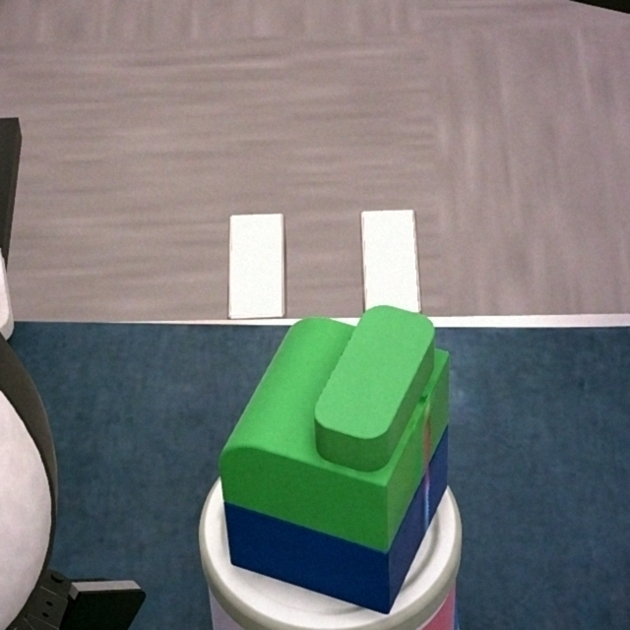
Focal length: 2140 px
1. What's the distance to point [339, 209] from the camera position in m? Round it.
about 2.1 m
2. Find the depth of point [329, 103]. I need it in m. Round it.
about 2.2 m
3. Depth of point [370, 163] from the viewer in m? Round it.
about 2.2 m
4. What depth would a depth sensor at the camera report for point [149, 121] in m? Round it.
about 2.2 m
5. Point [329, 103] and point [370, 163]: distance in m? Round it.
about 0.1 m
